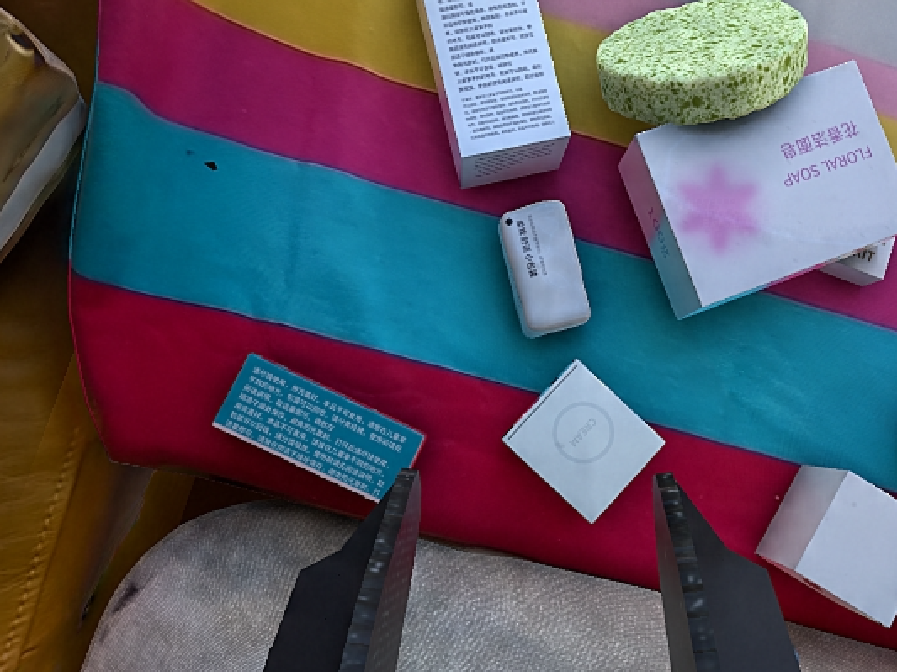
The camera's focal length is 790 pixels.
> Tell me the horizontal and vertical moves to align the end effector with the green round sponge.
Right: 50 mm / up: 50 mm.
> The small white box @ (x=611, y=442) left of the gripper? True or false?
False.
> What lateral correction lines the TCP up with the large white box @ (x=786, y=172)?
Right: 88 mm.
> Looking at the image, how far left or right of the fingertips is the spot at (x=823, y=430)?
Right: 116 mm.
> What's the forward offset of the large white box @ (x=786, y=172) from the fingertips along the tool axis?
153 mm.
> How deep is the green round sponge relative to the fingertips, in the gripper's pointing direction?
159 mm.
> Find the offset of the spot at (x=603, y=123) from the fingertip point, expressed in the gripper frame.
Right: 26 mm / up: 21 mm / forward: 208 mm.
> In the gripper's frame of reference, is the large white box @ (x=786, y=172) up or down from the jaws' axis, and how much?
Up: 17 mm.
